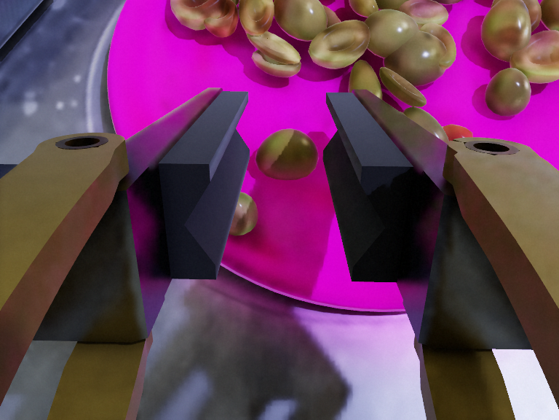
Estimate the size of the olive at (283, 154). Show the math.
Real size ≈ 1.9 cm
Opposite edges: (255, 154), (318, 154)
Size in pixels = 318 − 255 = 63 px
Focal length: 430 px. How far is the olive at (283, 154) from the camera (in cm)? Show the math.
Distance = focal length × real size / size in pixels = 430 × 1.9 / 63 = 13.0 cm
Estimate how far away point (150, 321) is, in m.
0.06
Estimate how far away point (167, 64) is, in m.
0.15
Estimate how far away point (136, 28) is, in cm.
15.1
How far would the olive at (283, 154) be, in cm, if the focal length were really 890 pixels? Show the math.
Distance = focal length × real size / size in pixels = 890 × 1.9 / 63 = 26.8 cm
